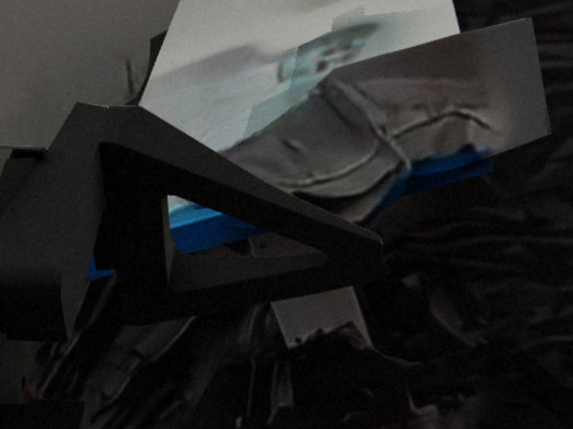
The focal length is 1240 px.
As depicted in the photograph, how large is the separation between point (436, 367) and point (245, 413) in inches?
11.51

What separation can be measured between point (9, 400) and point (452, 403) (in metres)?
1.492

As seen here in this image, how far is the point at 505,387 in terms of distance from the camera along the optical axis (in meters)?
1.753

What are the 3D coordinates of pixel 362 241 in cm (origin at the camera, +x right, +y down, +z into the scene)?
(2.0, 0.7, 33.0)

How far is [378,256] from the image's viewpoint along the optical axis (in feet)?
1.095

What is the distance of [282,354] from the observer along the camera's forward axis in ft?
5.966

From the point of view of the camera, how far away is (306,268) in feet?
1.112

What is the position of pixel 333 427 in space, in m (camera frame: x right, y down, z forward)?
(0.069, 0.313, 1.806)

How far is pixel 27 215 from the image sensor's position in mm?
300

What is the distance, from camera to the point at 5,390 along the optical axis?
12.64 inches

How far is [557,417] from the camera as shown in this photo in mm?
1738

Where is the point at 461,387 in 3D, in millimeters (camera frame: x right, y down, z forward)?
(252, 249, 1765)

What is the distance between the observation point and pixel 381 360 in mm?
1787

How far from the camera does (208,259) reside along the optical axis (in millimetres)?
357
